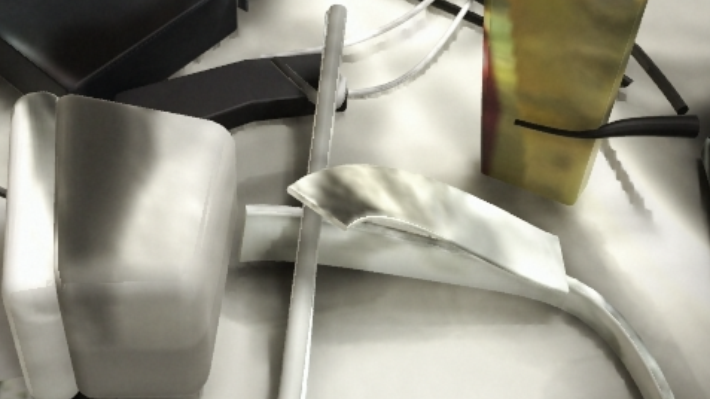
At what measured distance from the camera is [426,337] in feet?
1.64

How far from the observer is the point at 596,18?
475mm

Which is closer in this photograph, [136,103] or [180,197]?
[180,197]

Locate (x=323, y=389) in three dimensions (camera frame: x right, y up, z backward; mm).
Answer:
(-13, -78, -478)

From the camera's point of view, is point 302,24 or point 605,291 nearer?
point 605,291

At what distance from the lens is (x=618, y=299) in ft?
1.70

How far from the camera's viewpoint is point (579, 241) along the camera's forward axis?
541 millimetres

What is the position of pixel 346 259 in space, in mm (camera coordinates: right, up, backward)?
(-4, -27, -515)

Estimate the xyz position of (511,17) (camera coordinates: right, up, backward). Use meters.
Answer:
(0.066, 0.077, -0.493)

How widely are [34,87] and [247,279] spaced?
15.2 cm

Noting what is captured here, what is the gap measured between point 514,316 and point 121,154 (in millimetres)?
184

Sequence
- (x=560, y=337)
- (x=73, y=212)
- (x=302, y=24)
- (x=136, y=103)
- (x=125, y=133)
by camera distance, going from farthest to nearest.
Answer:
1. (x=302, y=24)
2. (x=136, y=103)
3. (x=560, y=337)
4. (x=125, y=133)
5. (x=73, y=212)

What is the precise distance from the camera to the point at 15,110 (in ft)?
1.59

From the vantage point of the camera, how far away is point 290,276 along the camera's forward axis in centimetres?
51.8

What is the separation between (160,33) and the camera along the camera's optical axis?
574 mm

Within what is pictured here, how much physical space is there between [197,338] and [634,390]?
7.29 inches

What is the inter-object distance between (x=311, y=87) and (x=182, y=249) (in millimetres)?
181

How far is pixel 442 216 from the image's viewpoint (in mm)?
484

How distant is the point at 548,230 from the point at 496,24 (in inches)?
4.12

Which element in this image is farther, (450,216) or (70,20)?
(70,20)

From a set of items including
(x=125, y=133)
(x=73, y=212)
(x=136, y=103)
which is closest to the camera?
(x=73, y=212)

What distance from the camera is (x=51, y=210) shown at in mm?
436

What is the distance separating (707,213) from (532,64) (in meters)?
0.12
